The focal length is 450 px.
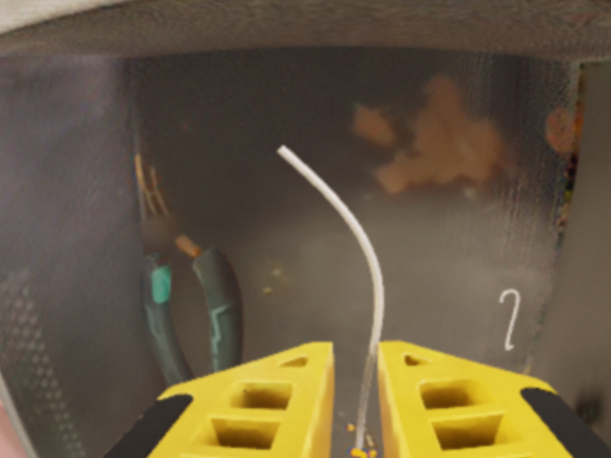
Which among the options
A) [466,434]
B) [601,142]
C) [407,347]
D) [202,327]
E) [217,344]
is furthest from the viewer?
[202,327]

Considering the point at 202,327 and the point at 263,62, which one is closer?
the point at 263,62

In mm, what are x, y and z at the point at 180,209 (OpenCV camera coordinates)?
(-65, -10, 226)

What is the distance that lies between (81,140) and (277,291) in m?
0.121

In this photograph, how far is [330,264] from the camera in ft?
0.684

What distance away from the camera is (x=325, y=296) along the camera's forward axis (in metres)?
0.215

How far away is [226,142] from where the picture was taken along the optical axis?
20.6cm

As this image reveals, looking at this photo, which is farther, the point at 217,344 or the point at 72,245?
the point at 217,344

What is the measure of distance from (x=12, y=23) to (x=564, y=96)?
0.629 feet

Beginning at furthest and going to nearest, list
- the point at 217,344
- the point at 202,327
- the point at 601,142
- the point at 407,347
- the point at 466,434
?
1. the point at 202,327
2. the point at 217,344
3. the point at 601,142
4. the point at 407,347
5. the point at 466,434

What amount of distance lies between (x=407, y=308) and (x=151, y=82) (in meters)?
0.168

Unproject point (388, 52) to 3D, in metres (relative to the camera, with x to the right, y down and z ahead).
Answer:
(0.033, -0.072, 0.171)

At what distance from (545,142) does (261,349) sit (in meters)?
0.176

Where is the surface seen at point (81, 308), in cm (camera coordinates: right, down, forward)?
(-11.1, 3.9, 19.8)

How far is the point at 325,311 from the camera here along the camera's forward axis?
0.218 metres

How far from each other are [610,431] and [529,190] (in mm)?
105

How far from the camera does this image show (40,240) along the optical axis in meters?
0.171

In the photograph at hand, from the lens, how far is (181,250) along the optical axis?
234 millimetres

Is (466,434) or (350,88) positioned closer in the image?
(466,434)

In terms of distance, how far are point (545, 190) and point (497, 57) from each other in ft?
0.193

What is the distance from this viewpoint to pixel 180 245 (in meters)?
0.233

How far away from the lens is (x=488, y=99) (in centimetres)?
16.4

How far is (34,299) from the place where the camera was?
170 millimetres
